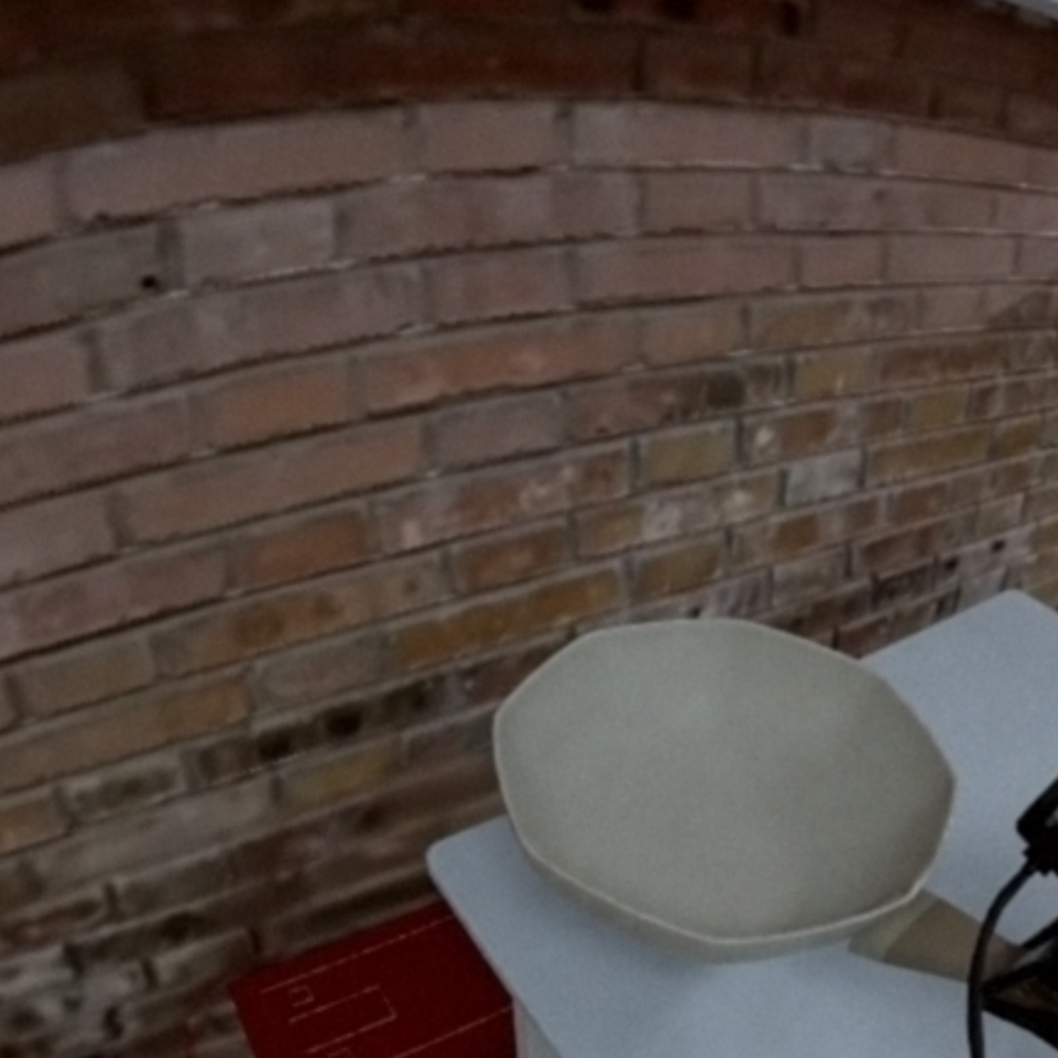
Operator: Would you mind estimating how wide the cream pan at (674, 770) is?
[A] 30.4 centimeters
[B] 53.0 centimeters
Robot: [A]
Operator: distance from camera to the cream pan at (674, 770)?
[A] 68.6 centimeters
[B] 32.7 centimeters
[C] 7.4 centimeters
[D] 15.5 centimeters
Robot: [A]
